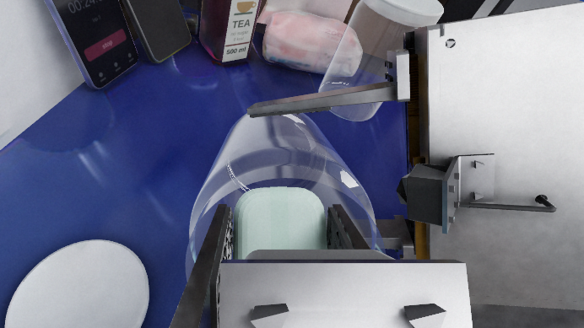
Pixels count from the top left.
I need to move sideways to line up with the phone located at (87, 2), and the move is 18.1 cm left.
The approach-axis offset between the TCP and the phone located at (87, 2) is 20.1 cm.
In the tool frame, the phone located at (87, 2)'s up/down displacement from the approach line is 13.1 cm up.
